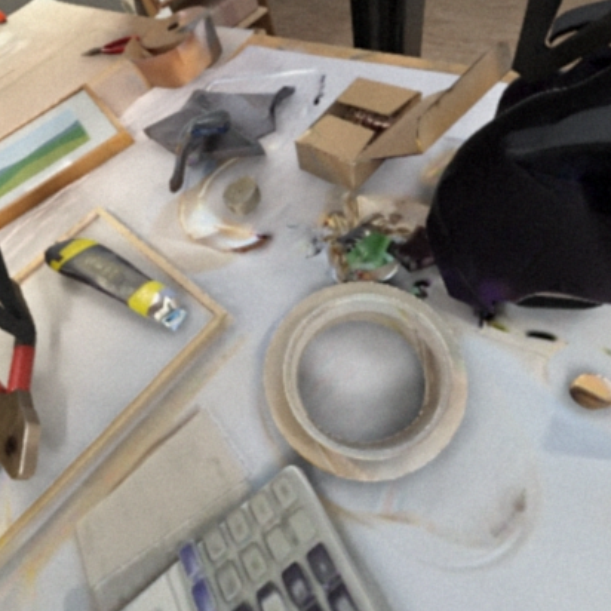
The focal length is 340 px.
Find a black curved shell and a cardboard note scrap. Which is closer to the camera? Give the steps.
Black curved shell: pixel (571, 221), depth ~ 16.1 cm
Cardboard note scrap: pixel (152, 516), depth ~ 19.8 cm
Depths: 16.1 < 19.8
Answer: black curved shell
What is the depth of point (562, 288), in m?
0.17
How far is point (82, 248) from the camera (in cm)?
29.4
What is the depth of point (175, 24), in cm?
46.4
